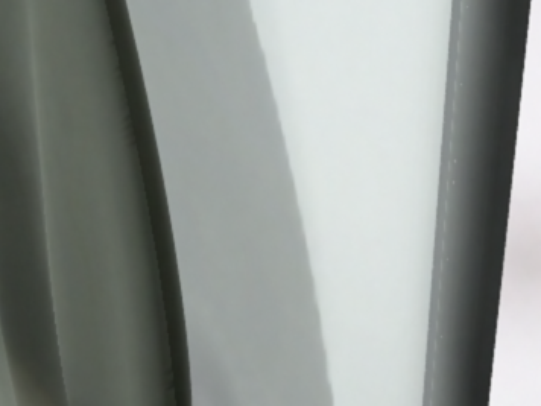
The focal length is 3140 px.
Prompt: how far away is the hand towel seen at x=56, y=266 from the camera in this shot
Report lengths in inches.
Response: 23.0

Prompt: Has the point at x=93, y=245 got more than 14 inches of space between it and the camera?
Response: Yep.

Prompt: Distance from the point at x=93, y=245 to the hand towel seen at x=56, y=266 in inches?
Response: 0.8

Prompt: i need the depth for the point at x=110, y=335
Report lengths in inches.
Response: 22.7

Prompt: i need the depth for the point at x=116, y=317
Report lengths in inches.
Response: 22.4

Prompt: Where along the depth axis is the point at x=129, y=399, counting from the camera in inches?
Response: 22.7

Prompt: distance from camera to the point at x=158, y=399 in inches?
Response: 22.2

